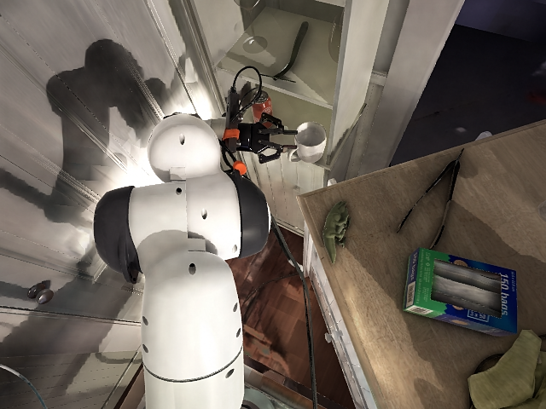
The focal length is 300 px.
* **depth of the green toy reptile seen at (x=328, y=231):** 74.8 centimeters.
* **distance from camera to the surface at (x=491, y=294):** 62.7 centimeters.
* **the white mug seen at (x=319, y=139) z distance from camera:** 93.7 centimeters.
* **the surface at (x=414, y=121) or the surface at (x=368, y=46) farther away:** The surface at (x=414, y=121).
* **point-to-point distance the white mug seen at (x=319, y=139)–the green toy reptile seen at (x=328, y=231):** 32.9 centimeters.
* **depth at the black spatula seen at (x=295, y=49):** 78.9 centimeters.
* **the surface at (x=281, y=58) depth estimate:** 81.6 centimeters.
